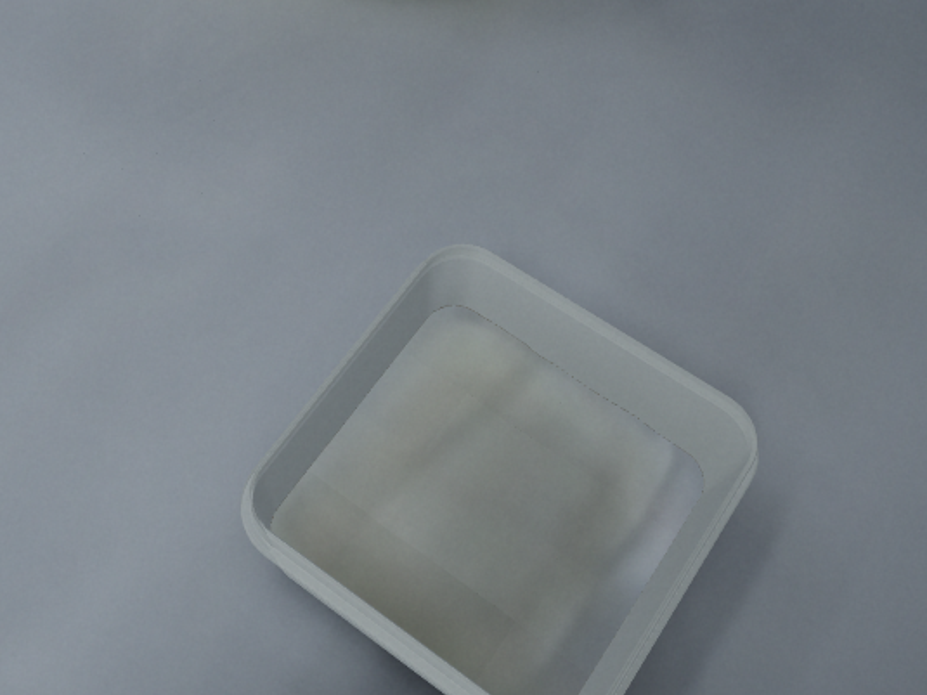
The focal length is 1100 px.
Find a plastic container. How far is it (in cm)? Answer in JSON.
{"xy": [470, 274], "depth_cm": 29.8}
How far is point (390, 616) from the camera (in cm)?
27.5
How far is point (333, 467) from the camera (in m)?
0.29
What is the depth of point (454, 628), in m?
0.27
